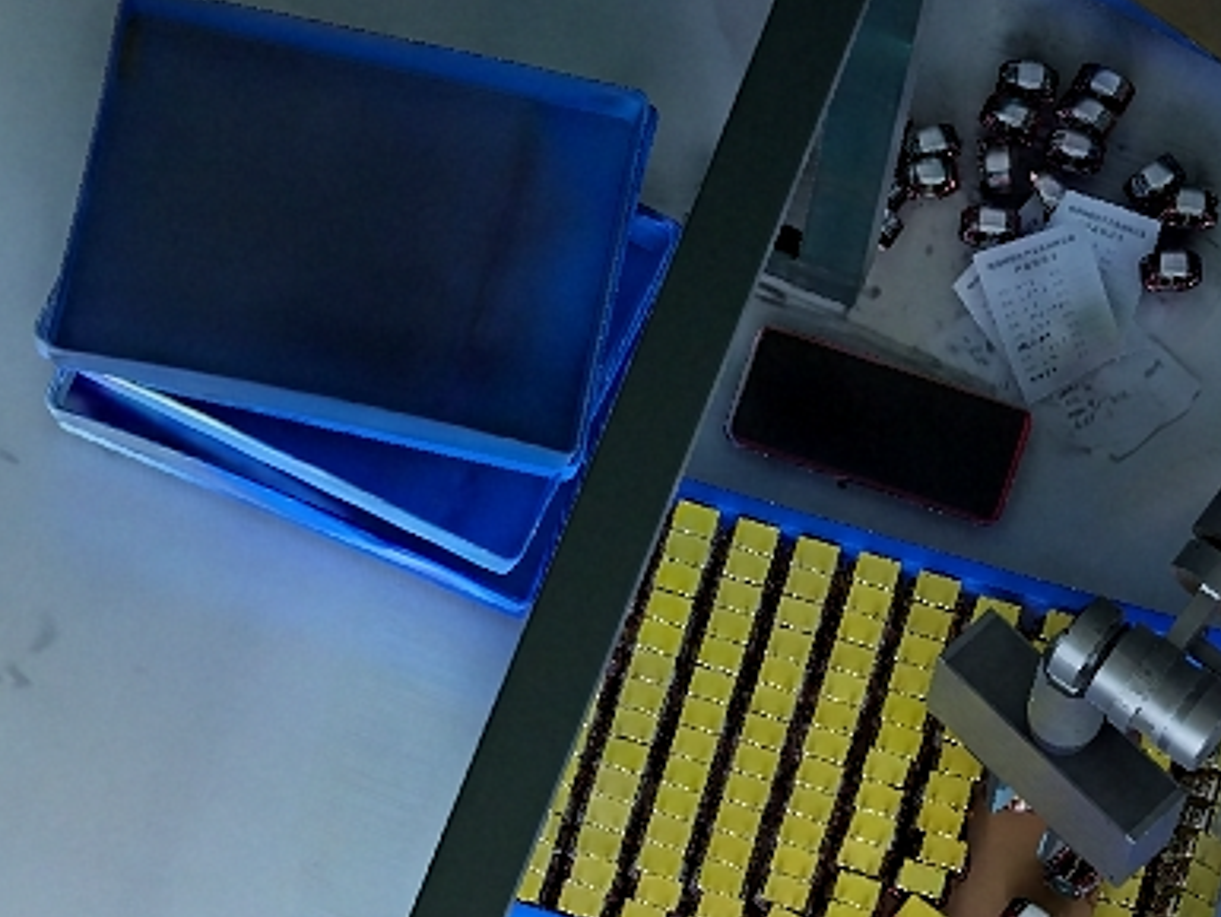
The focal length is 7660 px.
Could you tell me whether the empty blue tray @ (210, 153) would fit into a gap 0.5 m wide?
A) No B) Yes
B) Yes
Could you estimate how far the empty blue tray @ (210, 153) is from the camera?
A) 14.25 m B) 4.46 m C) 7.97 m
B) 4.46 m
